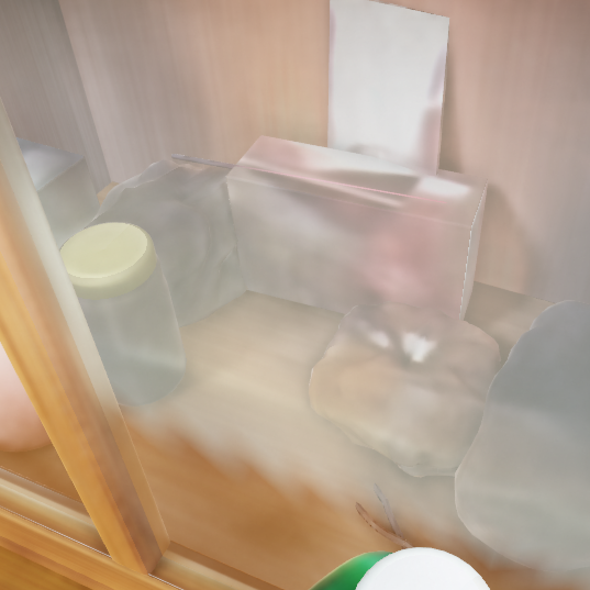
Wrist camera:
In this image, the depth of the spot at x=3, y=315 is roughly 22.7 cm.
The distance of the spot at x=3, y=315 from the spot at x=86, y=498 is about 11.4 cm.
The camera sees the spot at x=7, y=286 at a depth of 21.3 cm.
In the depth comparison of the spot at x=14, y=202 and the spot at x=86, y=498, the closer one is the spot at x=14, y=202.
The camera's distance to the spot at x=23, y=318 comes out to 22.2 cm.
